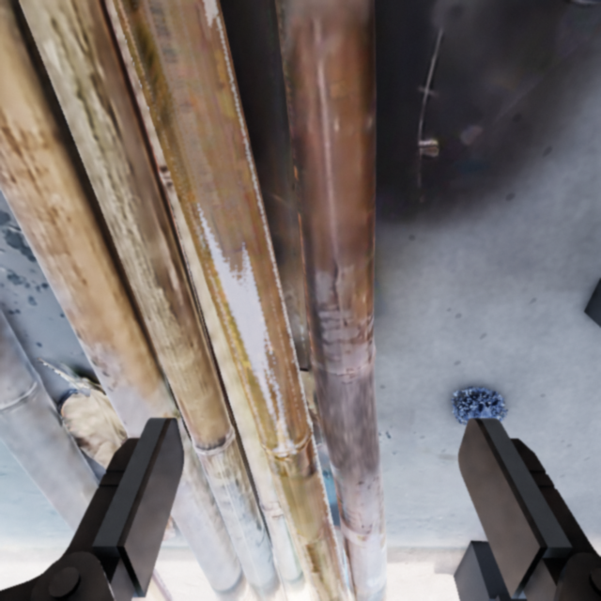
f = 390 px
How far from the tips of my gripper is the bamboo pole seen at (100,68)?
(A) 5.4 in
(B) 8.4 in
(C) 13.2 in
(C)

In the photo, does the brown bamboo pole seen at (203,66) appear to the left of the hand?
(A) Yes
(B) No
(A)

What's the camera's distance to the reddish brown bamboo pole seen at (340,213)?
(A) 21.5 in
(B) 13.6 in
(B)

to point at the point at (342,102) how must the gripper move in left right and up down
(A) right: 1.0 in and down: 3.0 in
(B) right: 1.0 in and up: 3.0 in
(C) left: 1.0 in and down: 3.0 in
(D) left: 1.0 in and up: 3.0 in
(B)

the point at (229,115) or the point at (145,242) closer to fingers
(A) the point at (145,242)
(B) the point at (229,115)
(B)

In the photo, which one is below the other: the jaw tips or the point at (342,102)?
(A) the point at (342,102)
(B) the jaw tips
(B)

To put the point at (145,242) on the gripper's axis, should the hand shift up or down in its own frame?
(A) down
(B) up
(A)

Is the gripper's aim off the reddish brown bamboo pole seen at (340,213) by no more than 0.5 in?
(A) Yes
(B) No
(B)

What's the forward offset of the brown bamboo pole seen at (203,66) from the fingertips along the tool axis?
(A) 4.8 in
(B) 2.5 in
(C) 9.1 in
(C)

